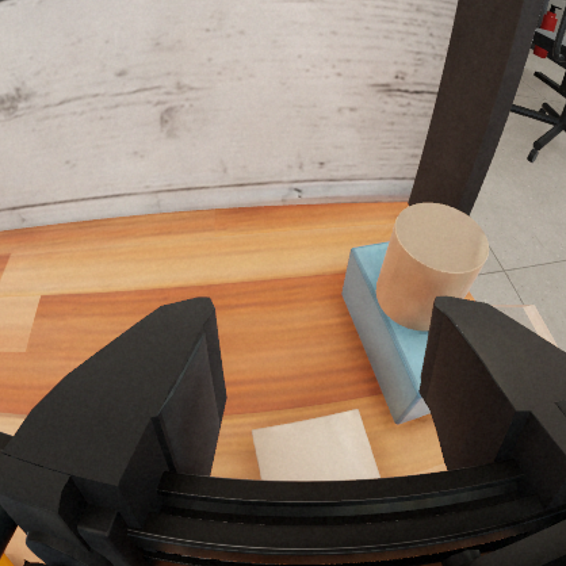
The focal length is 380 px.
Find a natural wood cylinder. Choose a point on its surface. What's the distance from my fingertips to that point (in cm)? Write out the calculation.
Where the fingertips would meet: at (326, 344), depth ≈ 7.6 cm
Natural wood cylinder: at (435, 255), depth ≈ 9.8 cm
Ahead = object depth - fingertip depth = 9.8 - 7.6 = 2.2 cm
Right of the fingertips ≈ 3.1 cm
Down from the fingertips ≈ -1.7 cm
Distance = √(ahead² + right² + down²) = √(2.2² + 3.1² + (-1.7)²) = 4.2 cm
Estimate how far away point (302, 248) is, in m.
0.178
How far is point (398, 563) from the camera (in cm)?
3.2
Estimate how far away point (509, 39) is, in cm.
10.4
